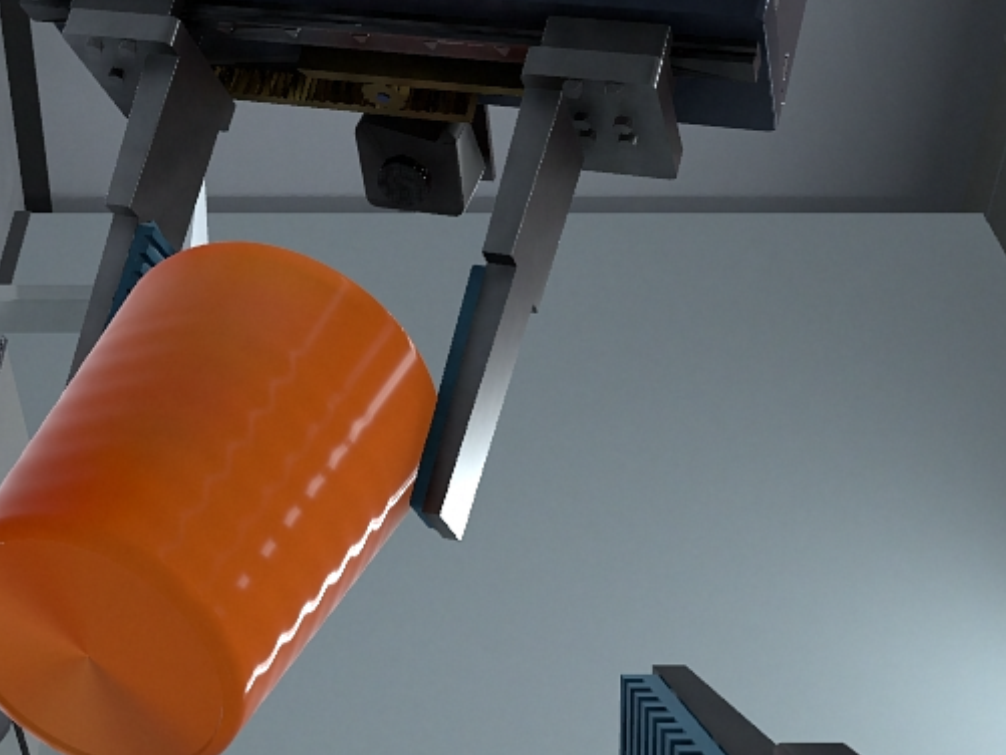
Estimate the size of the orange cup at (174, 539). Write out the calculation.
Real size: about 9.7 cm
Opposite edges: (39, 740), (351, 281)
Size in pixels = sqrt((351 - 39)^2 + (740 - 281)^2) = 555 px
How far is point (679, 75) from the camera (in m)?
0.333
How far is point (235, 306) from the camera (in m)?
0.306
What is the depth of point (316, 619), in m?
0.296
